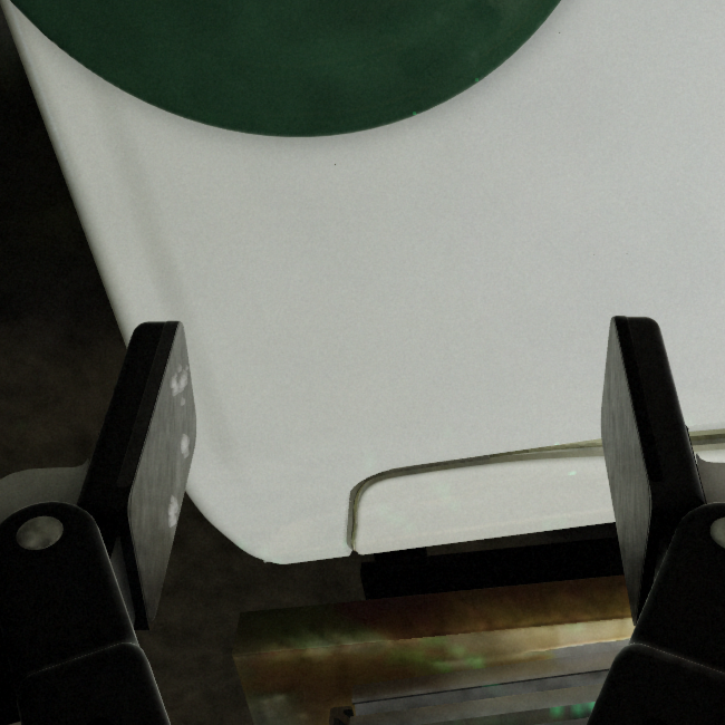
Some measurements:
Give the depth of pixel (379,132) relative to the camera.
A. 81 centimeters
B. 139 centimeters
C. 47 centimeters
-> C
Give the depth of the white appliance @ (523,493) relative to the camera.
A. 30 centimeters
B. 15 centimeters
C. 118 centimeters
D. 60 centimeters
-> D
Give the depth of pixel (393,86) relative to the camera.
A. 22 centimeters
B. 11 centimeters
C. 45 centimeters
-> C
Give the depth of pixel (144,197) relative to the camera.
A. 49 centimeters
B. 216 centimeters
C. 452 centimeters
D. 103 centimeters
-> A
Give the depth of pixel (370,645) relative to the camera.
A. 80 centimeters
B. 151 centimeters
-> A
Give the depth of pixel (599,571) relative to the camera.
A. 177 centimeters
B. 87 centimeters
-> A
